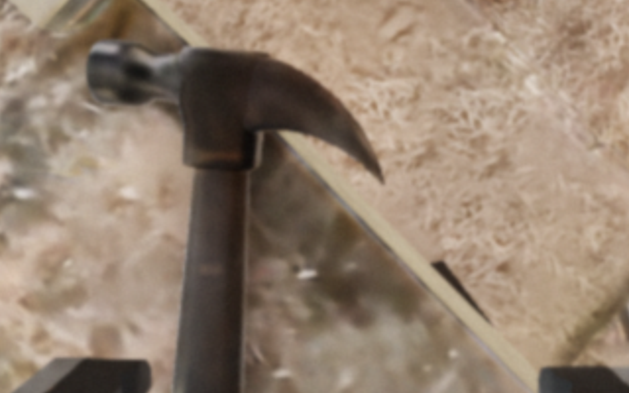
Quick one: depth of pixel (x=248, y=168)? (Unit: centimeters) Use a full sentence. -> The photo places pixel (x=248, y=168) at a depth of 20.3 cm.
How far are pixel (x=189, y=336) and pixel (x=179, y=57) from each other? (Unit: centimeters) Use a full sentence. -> A string stretched from pixel (x=189, y=336) to pixel (x=179, y=57) would measure 11.7 cm.
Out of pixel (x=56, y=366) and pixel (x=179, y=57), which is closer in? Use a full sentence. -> Of pixel (x=56, y=366) and pixel (x=179, y=57), the shallower in depth is pixel (x=56, y=366).
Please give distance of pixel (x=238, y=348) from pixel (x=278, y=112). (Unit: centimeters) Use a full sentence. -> Measured in 3D, the distance from pixel (x=238, y=348) to pixel (x=278, y=112) is 10.3 cm.
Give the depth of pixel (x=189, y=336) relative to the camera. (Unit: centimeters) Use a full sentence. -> In this image, the depth of pixel (x=189, y=336) is roughly 21.8 cm.
